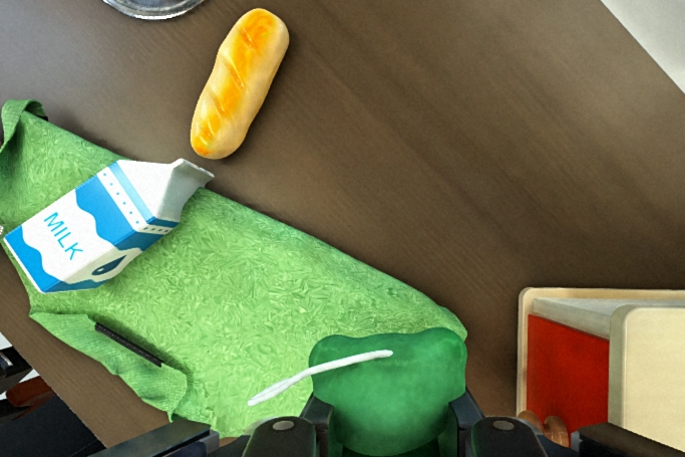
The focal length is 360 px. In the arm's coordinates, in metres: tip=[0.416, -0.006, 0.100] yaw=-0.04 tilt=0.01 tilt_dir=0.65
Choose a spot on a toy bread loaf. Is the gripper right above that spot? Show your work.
Toy bread loaf: at (233, 101)
Spot straight below the gripper: (387, 335)
Error right in the picture ≈ -0.093 m
Error up in the picture ≈ 0.142 m
Picture right, in the arm's axes = (cos(yaw), sin(yaw)) = (cos(-0.04), sin(-0.04)) = (0.999, -0.040)
Picture up, in the arm's axes = (-sin(yaw), cos(yaw)) = (0.040, 0.999)
Move = error right · picture right + error up · picture up = -0.093 · (0.999, -0.040) + 0.142 · (0.040, 0.999) = (-0.087, 0.146) m
New position = tip + move = (0.416, -0.006) + (-0.087, 0.146) = (0.329, 0.140) m
Length of the move = √((-0.087)² + 0.146²) = 0.170 m
Lined up (within 0.02 m)? 0.170 ≥ 0.02, so no
